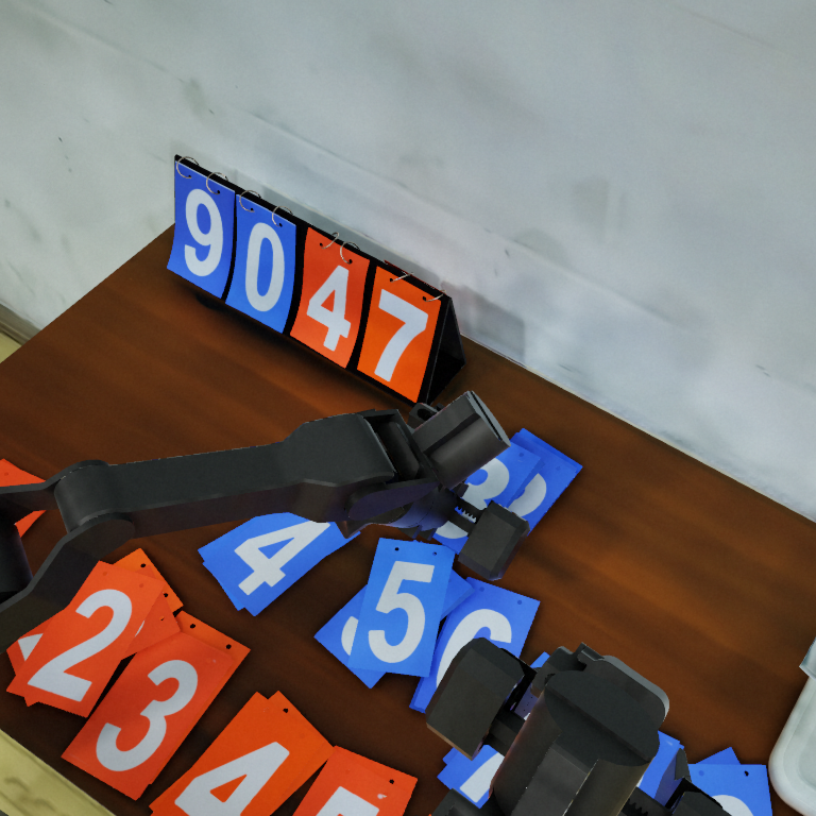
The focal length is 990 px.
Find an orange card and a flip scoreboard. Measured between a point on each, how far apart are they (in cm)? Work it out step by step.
Orange card: pixel (173, 680), depth ≈ 90.1 cm
Flip scoreboard: pixel (423, 343), depth ≈ 104.3 cm
Difference across the image ≈ 38.1 cm
Depth difference = 104.3 - 90.1 = 14.2 cm
Total distance = √(difference across the image² + depth difference²) = √(38.1² + 14.2²) = 40.7 cm
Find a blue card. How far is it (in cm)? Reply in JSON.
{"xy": [332, 634], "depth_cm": 93.8}
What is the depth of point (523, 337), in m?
1.157
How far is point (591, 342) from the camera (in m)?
1.097
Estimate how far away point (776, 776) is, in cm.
89.1
